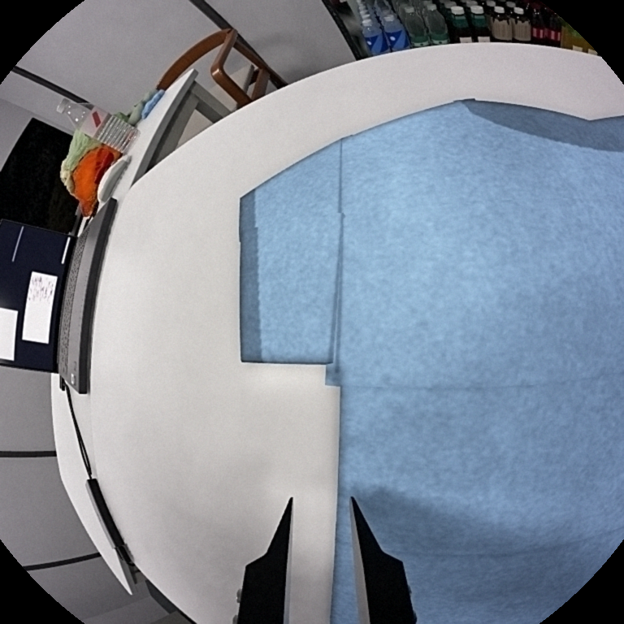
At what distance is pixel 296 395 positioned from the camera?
125mm

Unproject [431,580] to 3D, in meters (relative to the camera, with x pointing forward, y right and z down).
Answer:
(0.069, 0.056, 0.126)

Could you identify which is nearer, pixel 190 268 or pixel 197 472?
pixel 197 472

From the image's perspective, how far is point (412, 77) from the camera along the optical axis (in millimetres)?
121

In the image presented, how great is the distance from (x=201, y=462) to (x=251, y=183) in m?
0.197

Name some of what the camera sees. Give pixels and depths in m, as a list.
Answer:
- clear plastic bottle [95, 124]: 0.314 m
- usb hub [110, 527]: 0.218 m
- brown wooden chair [232, 84]: 0.632 m

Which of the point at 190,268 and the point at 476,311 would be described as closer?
the point at 476,311

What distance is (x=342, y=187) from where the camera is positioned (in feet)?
0.414

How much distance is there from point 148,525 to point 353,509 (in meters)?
0.268

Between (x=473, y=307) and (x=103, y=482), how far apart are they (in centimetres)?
47.4

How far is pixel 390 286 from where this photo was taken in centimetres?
10.7

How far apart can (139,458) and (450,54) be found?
435 mm

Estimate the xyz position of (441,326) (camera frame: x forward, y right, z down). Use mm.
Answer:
(95, 50, 5)

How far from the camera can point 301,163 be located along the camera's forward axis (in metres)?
0.143

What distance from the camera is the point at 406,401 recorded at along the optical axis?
0.096 meters

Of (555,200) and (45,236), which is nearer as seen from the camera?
(555,200)

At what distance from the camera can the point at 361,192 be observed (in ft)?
0.395

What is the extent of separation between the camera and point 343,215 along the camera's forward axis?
0.123 m
